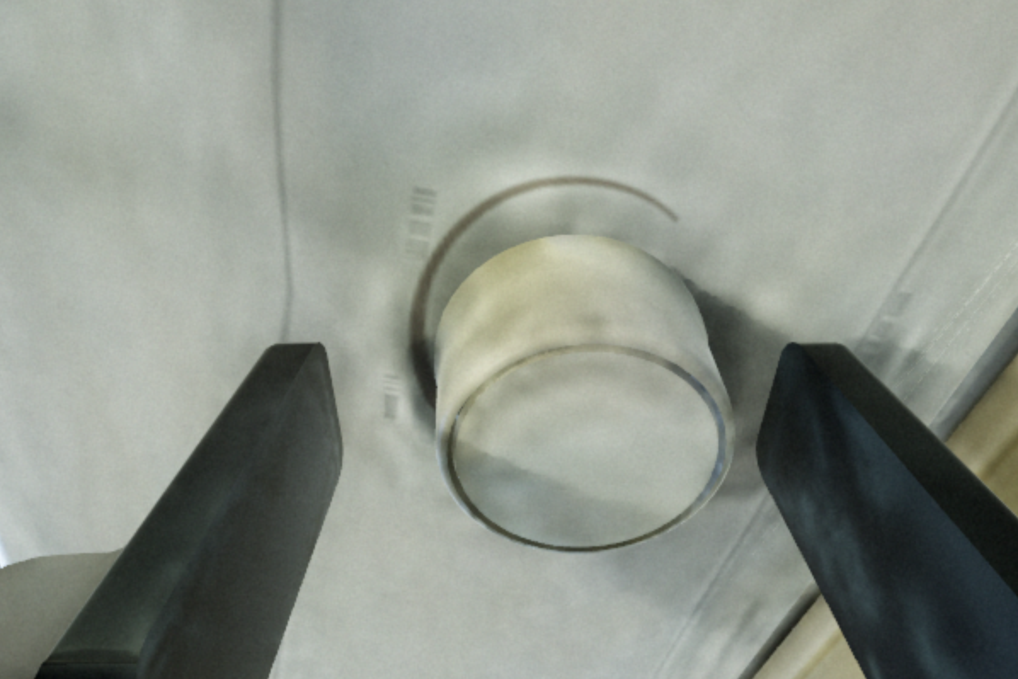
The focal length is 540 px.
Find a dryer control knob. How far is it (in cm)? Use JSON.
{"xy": [632, 409], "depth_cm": 5.9}
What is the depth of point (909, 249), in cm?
7.3
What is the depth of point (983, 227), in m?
0.071
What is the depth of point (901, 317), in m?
0.078
